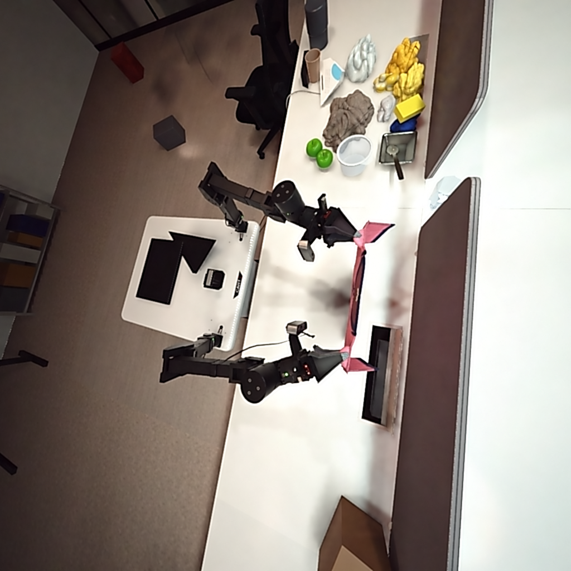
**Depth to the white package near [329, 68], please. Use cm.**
approx. 94.6cm

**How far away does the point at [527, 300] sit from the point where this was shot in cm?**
approx. 64.5cm

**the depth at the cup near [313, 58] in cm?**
approx. 96.9cm

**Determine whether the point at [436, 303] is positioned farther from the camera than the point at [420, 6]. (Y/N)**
N

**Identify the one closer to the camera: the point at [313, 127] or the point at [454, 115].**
the point at [454, 115]

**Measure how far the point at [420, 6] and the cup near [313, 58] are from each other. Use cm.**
approx. 56.0cm

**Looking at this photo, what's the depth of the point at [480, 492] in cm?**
approx. 60.8cm

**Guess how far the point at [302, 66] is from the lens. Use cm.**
approx. 99.2cm

